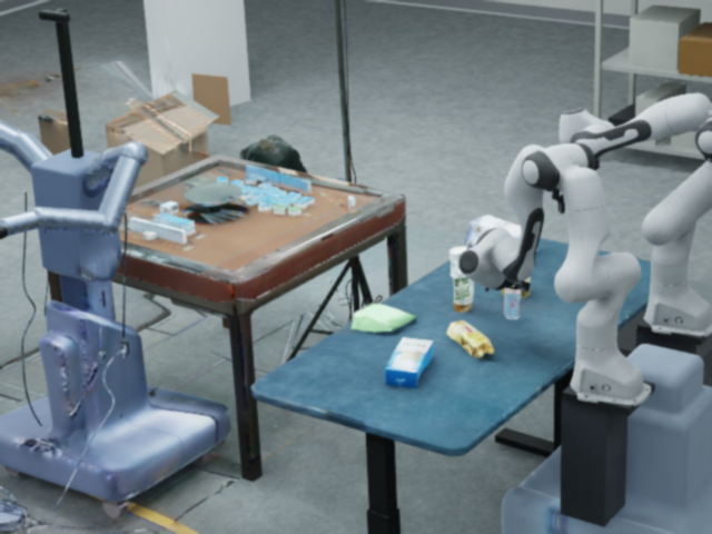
The light green pouch at <363, 317> lies at roughly 473cm from the camera.
The estimated depth of the yellow snack packet at <474, 339> from the camera is 453cm.
Of the bottle at <463, 300> and the long white block at <171, 233>, the one in front from the camera's view is the bottle.
Between the spot at pixel <607, 502> and the spot at pixel <233, 221>, the one that comes first in depth is the spot at pixel <607, 502>.
The bottle at <463, 300> and the light green pouch at <363, 317> sit about 33cm from each other.
Comparing how far the spot at pixel <297, 245> and the spot at pixel <569, 333> are from the camera, the farther is the spot at pixel <297, 245>.
distance from the yellow snack packet at <474, 339> to the long white block at <171, 233> is roughly 148cm
The vector from the spot at pixel <233, 221> to the spot at pixel <569, 333> has a length of 158cm.
